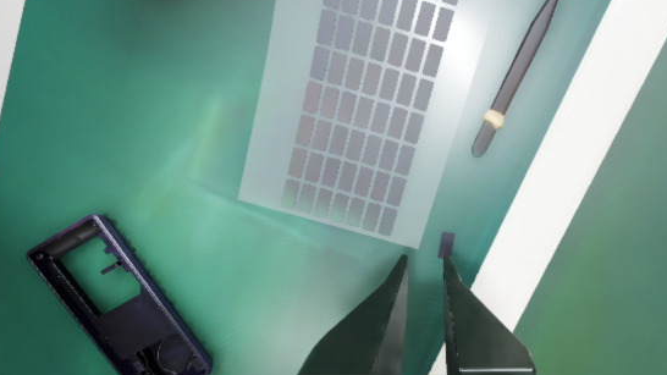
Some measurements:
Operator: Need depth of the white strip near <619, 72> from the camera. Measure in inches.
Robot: 6.9 inches.
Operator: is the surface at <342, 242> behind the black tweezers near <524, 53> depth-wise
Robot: Yes.
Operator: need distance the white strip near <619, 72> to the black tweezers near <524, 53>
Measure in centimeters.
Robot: 5.9 centimeters.
